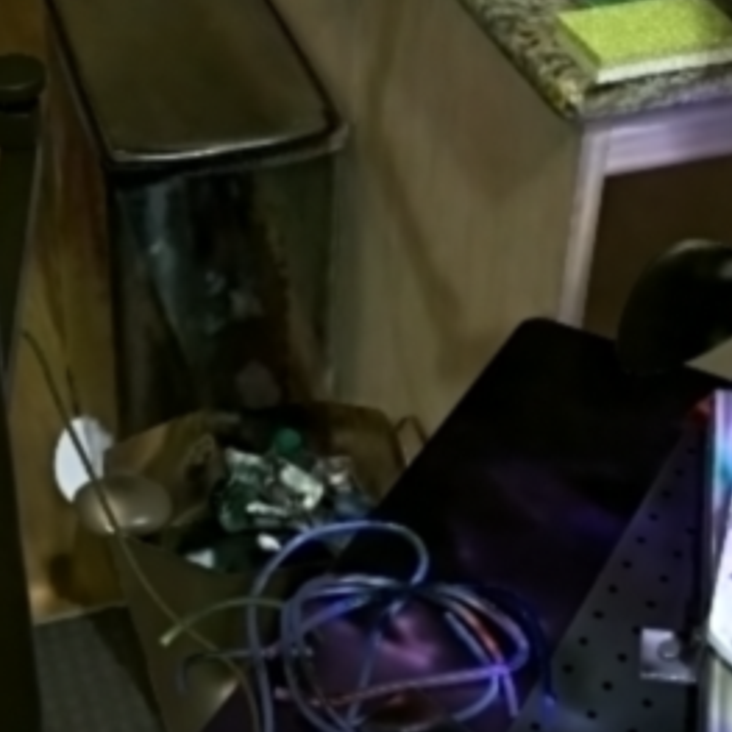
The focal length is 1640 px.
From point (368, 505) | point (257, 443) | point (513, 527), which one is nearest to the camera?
point (513, 527)

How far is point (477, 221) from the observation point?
1.441 m

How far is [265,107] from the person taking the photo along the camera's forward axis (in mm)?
1715

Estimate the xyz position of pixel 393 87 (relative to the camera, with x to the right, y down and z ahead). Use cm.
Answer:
(2.6, -26.7, 157.1)

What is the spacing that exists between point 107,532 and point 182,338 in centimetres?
25.8

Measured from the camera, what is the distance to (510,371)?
1275 millimetres

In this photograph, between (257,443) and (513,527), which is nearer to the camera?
(513,527)

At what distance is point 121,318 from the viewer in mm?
1771

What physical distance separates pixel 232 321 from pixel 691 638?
2.790 ft

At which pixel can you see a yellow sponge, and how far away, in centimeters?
(711,37), 117.6 centimeters

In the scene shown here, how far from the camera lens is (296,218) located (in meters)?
1.728

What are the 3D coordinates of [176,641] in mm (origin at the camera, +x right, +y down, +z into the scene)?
(-195, 282, 1690)

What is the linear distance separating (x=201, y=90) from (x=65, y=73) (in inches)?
6.59

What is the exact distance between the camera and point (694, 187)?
1.923m

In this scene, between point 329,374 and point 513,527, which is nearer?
point 513,527

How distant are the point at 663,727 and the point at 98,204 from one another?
93.8 cm

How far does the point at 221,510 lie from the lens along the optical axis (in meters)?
1.728

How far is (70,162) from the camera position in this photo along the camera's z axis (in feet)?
6.223
